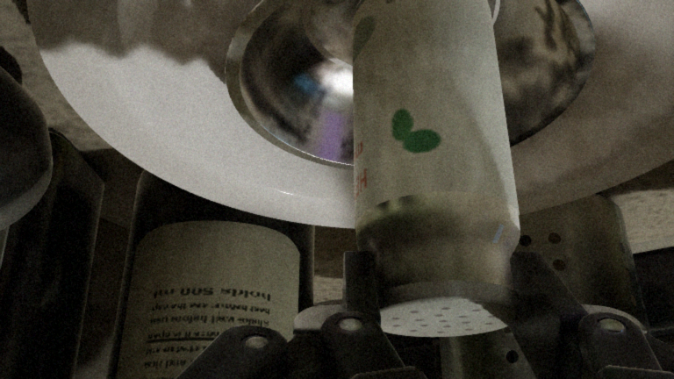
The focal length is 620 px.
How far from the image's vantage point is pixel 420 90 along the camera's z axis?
0.550 feet

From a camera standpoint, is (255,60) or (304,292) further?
(304,292)

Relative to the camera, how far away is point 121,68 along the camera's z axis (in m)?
0.193

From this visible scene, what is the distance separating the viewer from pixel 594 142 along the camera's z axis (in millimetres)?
245

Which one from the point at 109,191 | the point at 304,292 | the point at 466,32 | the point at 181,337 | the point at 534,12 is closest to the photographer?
the point at 466,32

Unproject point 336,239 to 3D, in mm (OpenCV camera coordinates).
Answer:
(0, 34, 413)

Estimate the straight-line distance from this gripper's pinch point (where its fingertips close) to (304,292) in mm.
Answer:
132

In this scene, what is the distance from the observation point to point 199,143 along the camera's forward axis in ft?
0.790

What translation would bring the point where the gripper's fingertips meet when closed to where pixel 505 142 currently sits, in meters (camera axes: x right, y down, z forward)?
(0.019, -0.038, 0.001)

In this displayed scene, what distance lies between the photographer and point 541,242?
331 millimetres

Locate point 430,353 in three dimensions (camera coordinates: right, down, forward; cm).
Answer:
(7.3, 12.8, 48.1)

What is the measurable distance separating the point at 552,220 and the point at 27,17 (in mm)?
267

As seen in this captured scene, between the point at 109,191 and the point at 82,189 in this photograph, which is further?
the point at 109,191

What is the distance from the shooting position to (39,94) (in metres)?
0.263

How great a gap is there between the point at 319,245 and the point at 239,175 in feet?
0.560

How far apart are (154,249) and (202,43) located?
105 mm

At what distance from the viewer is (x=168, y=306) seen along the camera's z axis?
26.1 centimetres

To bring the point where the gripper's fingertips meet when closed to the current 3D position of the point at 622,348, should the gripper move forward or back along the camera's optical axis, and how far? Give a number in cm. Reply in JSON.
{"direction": "back", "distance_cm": 5.6}

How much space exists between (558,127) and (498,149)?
0.099 m

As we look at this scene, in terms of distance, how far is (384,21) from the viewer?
183mm

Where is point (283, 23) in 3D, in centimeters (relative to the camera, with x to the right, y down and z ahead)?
(-1.8, -5.7, 21.1)

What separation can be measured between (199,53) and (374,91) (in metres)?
0.075

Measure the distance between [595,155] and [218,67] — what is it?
0.152 m

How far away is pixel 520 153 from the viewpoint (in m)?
0.265

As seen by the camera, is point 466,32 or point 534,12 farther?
point 534,12

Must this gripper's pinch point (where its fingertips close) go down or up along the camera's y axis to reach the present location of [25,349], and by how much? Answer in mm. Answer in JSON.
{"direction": "down", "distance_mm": 39}

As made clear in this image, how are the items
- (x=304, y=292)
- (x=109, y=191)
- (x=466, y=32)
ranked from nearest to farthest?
(x=466, y=32), (x=304, y=292), (x=109, y=191)
